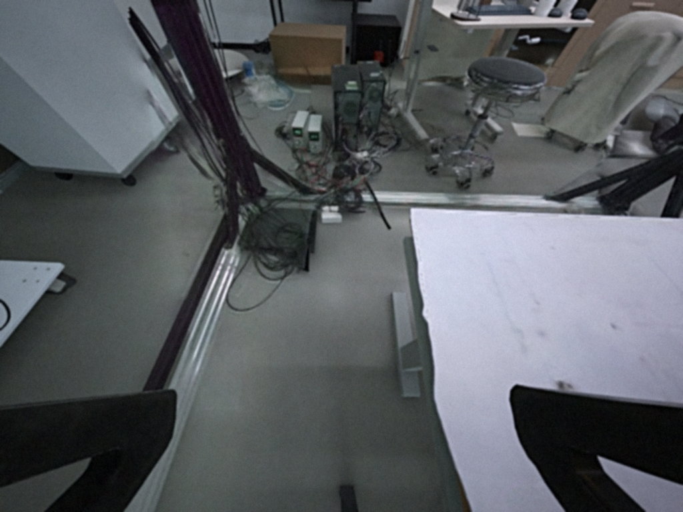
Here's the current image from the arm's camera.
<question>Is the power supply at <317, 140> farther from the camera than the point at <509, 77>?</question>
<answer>yes</answer>
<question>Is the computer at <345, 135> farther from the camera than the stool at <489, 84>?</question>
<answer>yes</answer>
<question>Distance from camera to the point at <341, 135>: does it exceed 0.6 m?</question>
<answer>yes</answer>
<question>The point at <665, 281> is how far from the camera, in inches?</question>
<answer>15.4 in</answer>
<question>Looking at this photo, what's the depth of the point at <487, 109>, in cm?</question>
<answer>115.4 cm</answer>
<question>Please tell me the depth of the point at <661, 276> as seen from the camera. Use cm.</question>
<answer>39.8 cm</answer>
